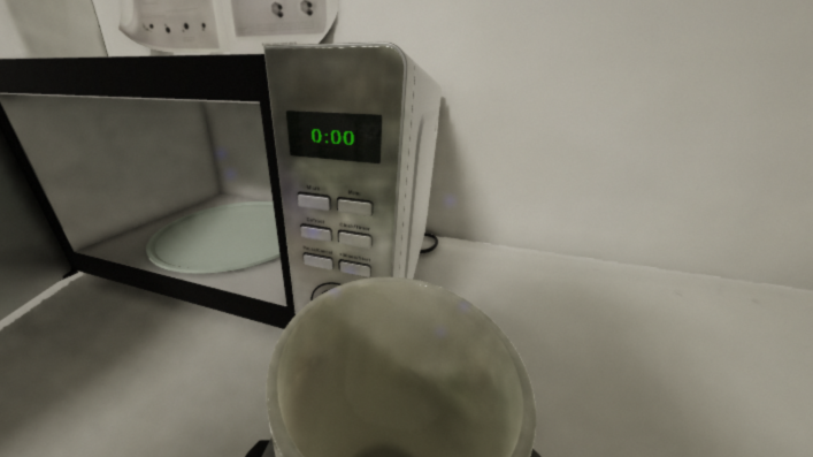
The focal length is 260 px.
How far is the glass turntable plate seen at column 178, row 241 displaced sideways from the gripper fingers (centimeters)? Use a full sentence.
To be in line with the glass turntable plate seen at column 178, row 241, the fingertips should slide 26.1cm left.
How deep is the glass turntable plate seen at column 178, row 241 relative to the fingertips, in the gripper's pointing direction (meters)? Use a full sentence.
The forward offset of the glass turntable plate seen at column 178, row 241 from the gripper's fingertips along the gripper's pointing direction is 0.240m.
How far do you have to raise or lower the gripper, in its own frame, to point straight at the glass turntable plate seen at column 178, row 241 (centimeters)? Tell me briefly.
The gripper should go 6.6cm up.
